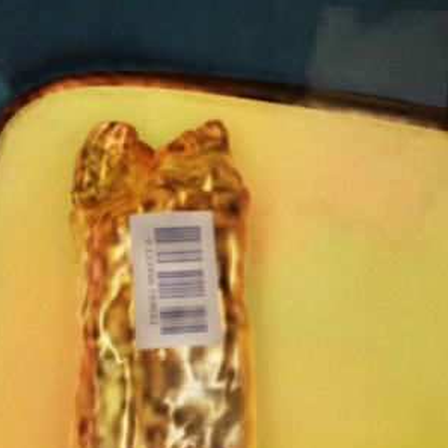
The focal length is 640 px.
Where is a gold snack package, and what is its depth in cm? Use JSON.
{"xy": [154, 350], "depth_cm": 18.4}
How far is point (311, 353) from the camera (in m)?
0.224
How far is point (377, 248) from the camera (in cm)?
23.0
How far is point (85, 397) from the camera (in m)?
0.185
